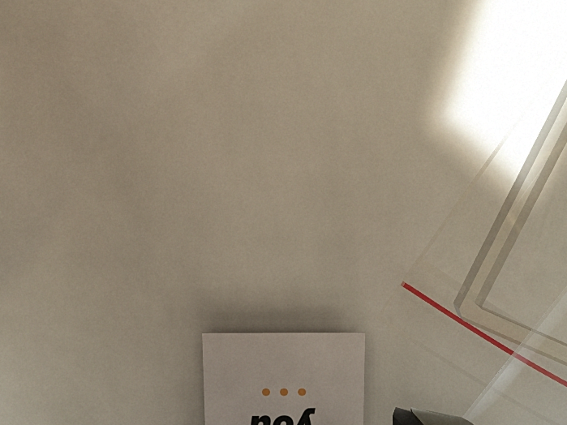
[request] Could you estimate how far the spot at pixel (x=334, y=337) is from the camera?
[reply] about 13.1cm
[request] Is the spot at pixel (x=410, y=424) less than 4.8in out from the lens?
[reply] yes
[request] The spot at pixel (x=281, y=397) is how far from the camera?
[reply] about 13.3cm
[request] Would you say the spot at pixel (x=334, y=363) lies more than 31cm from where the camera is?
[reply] no
